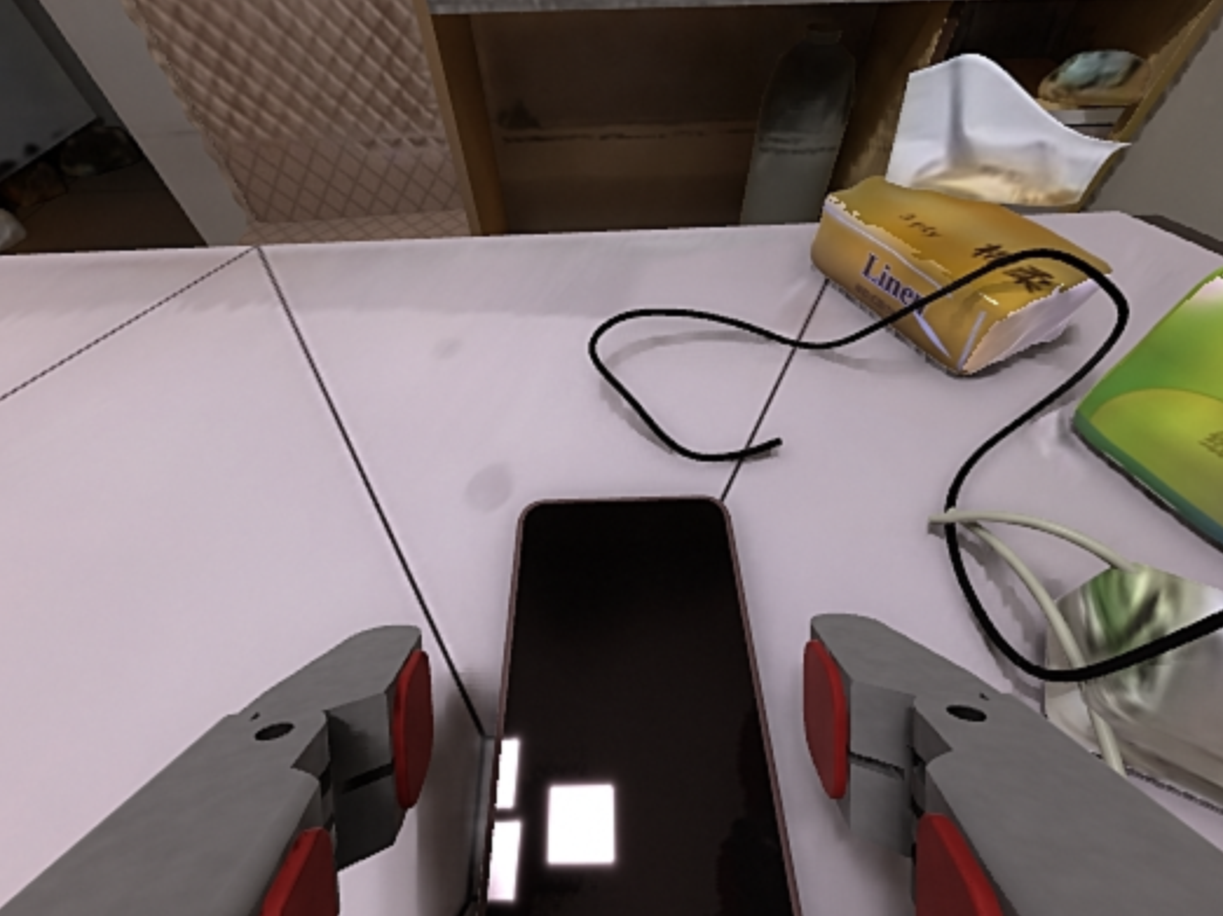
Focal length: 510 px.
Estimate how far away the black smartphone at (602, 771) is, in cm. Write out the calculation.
Physical size: about 8.7 cm
Edge pixels: (492, 771), (777, 771)
Apparent size = 777 - 492 = 285 px
Distance from the camera = focal length * physical size / apparent size = 510 * 8.7 / 285 = 15.6 cm
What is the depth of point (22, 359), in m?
0.295
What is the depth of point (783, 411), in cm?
26.0
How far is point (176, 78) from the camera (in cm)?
77.8
